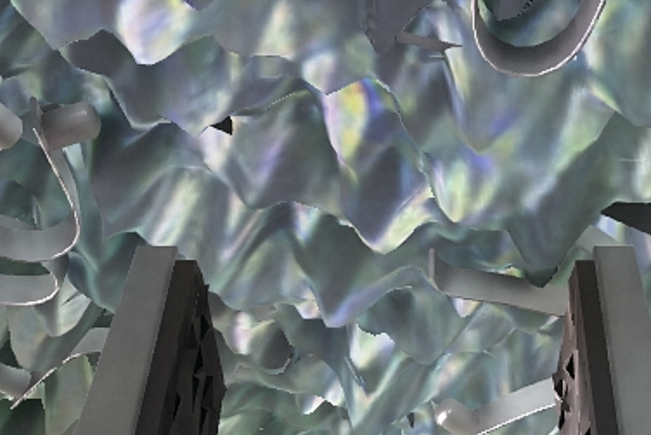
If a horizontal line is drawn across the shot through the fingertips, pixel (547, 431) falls below it.
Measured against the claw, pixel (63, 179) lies left.
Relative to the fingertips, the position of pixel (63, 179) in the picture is higher.
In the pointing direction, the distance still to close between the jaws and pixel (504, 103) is 4.7 cm.
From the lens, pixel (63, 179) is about 17.2 cm away.
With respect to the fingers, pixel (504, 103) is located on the right.
